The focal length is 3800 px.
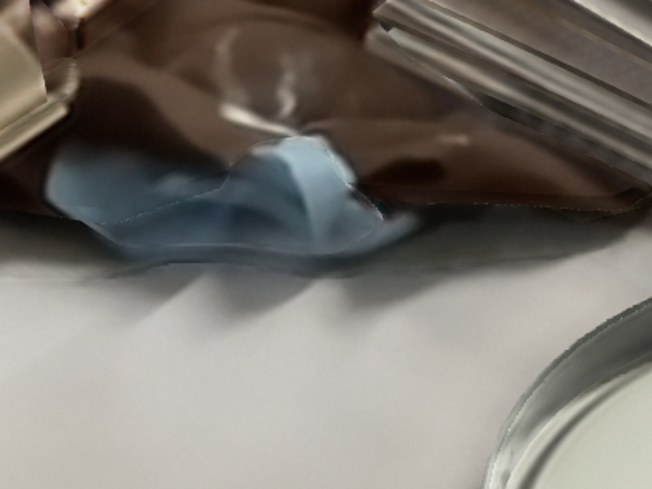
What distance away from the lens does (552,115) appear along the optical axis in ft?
2.346

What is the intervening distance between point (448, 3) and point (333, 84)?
0.096ft

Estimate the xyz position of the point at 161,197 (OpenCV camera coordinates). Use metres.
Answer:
(-0.030, -0.009, 0.688)

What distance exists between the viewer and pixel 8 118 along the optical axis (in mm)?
670

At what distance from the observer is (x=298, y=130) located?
70.4cm

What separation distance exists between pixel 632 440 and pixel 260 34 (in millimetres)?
120

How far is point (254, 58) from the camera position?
2.368 feet

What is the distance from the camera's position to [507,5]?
2.388ft

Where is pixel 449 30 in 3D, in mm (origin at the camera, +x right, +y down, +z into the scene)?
(24, -41, 725)

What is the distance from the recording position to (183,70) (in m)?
0.715

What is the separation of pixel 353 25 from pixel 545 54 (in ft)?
0.127

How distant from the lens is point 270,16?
73.1cm

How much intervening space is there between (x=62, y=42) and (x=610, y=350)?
12.5cm

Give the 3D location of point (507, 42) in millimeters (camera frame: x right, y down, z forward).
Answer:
(34, -38, 723)

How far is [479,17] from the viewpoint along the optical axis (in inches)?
28.51

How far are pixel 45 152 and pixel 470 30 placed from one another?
8.9cm

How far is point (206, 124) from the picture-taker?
2.300 feet
